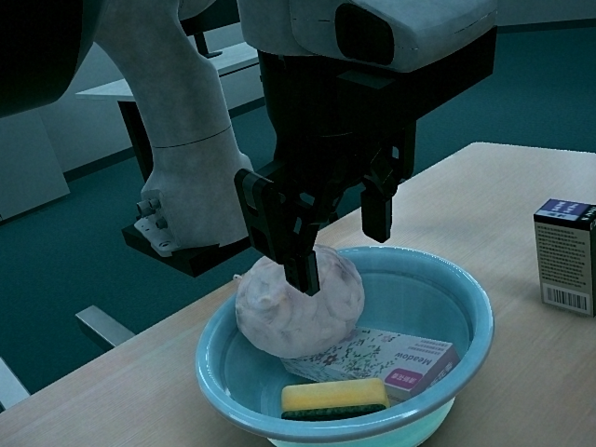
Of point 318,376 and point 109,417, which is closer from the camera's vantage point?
point 318,376

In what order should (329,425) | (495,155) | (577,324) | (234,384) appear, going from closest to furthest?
(329,425)
(234,384)
(577,324)
(495,155)

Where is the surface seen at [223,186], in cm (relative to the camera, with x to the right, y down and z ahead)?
(-9.6, -4.8, 73.4)

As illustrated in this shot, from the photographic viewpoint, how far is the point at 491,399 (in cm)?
43.5

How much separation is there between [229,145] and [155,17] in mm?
184

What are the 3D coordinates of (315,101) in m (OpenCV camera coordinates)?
(0.009, -0.063, 0.294)

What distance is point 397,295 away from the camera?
517 millimetres

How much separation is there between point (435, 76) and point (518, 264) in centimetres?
39.3

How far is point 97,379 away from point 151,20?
38.3cm

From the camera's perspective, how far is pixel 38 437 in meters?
0.504

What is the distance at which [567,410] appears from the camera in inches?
16.15

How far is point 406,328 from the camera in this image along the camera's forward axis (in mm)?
514

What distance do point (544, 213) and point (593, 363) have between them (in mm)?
126

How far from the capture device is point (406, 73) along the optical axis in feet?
0.809

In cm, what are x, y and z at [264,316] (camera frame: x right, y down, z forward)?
(-2.6, 7.3, 44.7)

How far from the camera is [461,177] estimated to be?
2.757 ft

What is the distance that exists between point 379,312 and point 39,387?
5.605 ft

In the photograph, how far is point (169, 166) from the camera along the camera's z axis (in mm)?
722

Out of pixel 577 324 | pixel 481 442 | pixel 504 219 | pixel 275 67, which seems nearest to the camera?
pixel 275 67

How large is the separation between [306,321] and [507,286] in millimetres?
240

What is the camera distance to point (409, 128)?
0.379 metres

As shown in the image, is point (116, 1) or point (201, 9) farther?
point (201, 9)
